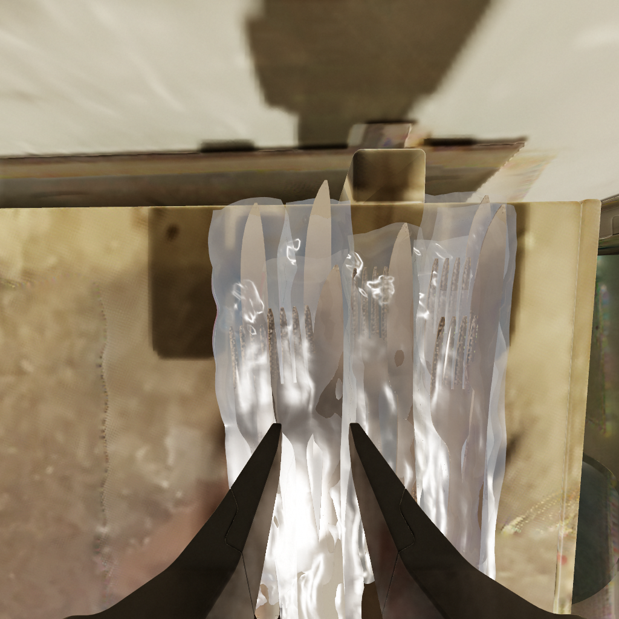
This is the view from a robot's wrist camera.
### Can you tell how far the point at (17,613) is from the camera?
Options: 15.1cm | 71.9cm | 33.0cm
15.1cm

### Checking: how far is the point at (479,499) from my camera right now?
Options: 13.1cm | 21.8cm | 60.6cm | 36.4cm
13.1cm

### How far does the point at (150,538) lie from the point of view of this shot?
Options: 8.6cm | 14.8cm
14.8cm

